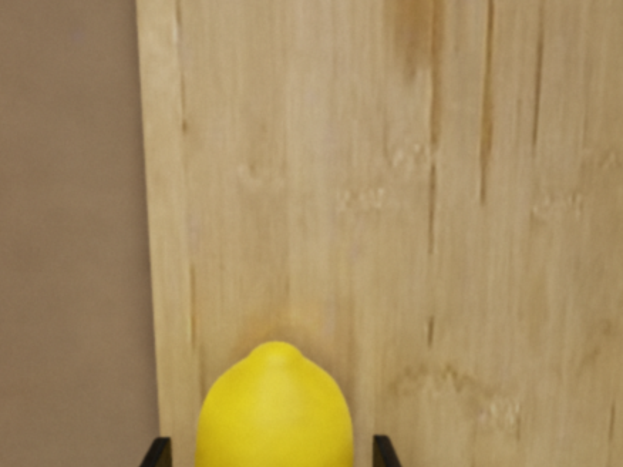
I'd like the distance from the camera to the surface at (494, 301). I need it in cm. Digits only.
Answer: 18.9
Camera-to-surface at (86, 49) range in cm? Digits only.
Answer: 18.3
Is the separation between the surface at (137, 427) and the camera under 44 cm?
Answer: yes
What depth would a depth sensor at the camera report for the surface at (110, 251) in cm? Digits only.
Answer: 19.1
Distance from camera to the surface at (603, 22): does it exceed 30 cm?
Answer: no
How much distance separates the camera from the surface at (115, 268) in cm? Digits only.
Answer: 19.2
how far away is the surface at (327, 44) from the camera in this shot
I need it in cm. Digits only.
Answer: 17.5
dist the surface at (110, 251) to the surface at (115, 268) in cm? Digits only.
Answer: 0.9
